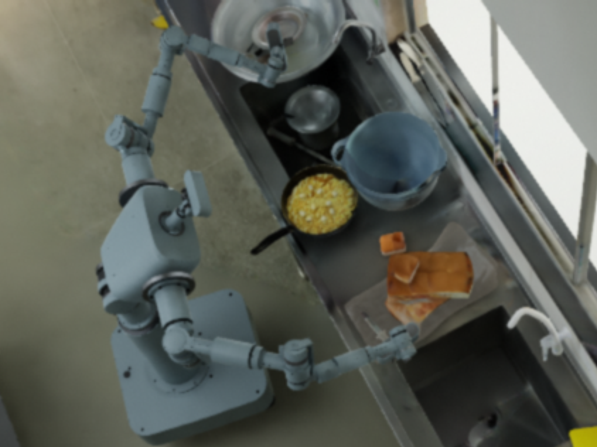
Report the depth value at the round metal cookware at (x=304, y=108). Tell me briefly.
I'd say 4.29 m.
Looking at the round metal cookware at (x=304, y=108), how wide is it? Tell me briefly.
Best guess: 0.21 m.
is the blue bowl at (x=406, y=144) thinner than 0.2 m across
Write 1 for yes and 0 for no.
0
